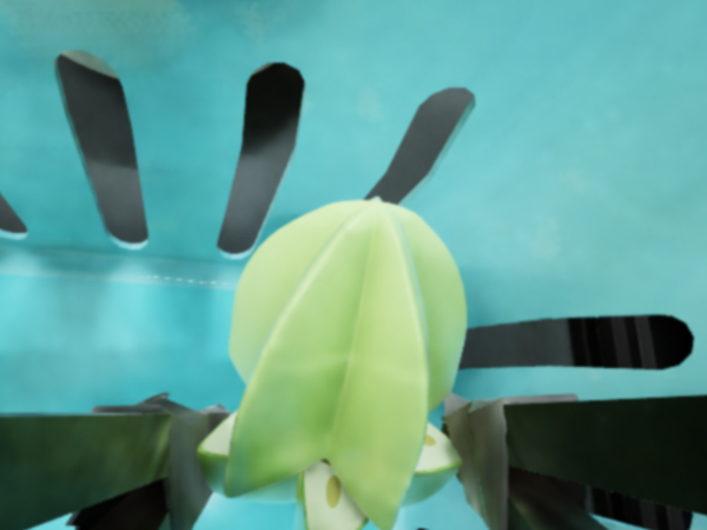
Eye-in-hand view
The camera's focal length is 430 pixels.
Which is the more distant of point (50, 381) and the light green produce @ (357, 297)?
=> Point (50, 381)
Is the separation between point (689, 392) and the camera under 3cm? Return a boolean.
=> False
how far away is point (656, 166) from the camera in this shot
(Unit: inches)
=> 3.2in
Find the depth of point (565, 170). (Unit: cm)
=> 9.1cm
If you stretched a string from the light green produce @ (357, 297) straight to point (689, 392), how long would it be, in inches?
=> 2.6in
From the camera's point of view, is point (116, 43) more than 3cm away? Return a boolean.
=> True
